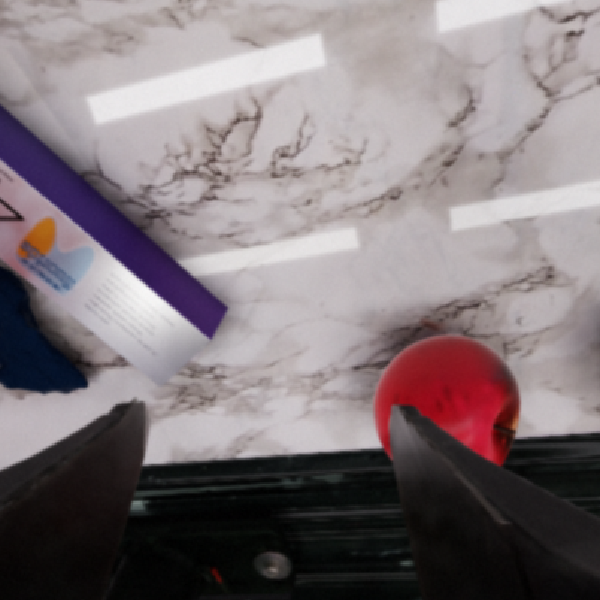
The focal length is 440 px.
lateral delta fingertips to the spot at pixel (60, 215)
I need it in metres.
0.107 to the left
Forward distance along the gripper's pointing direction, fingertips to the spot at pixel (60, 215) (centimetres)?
11.2
